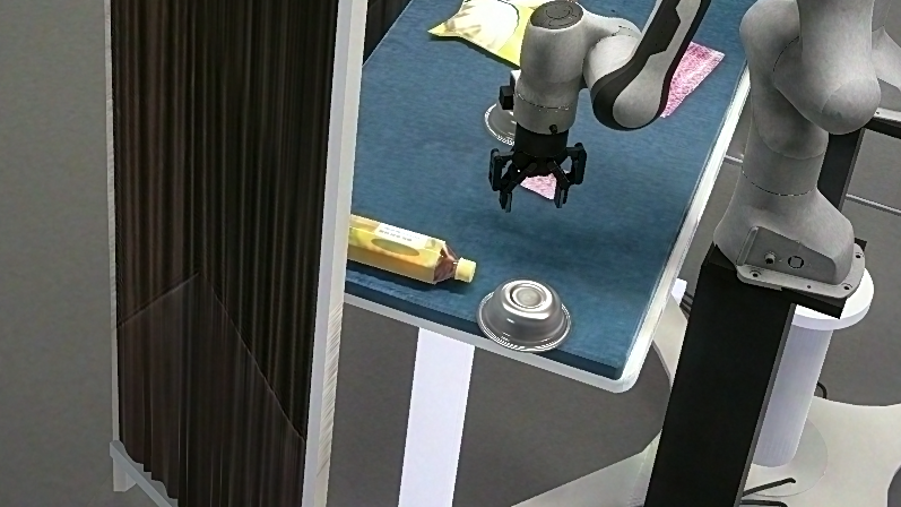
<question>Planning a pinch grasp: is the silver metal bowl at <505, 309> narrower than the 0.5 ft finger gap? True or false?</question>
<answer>true</answer>
